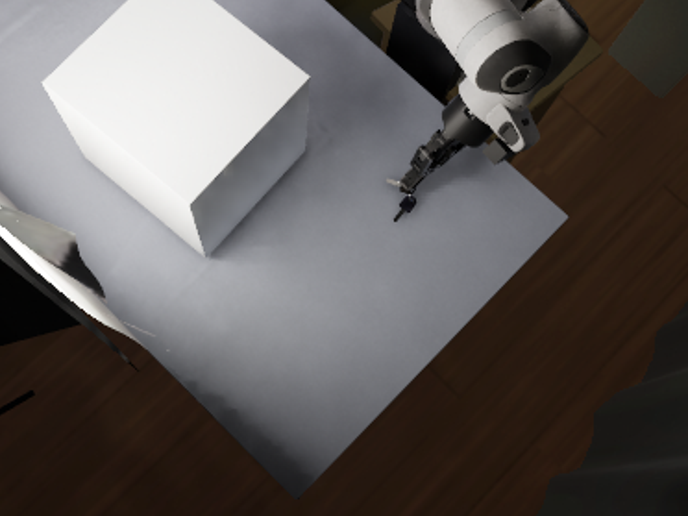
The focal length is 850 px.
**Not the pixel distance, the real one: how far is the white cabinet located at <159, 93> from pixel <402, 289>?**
Close to 1.5 feet.

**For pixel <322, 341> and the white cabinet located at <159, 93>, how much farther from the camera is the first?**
Depth difference is 0.6 feet.

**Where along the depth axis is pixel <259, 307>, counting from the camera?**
It's roughly 4.1 feet from the lens.

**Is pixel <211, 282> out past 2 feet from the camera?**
Yes

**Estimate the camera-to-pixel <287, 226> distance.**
It's about 4.3 feet away.

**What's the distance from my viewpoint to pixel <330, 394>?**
That's 4.1 feet.

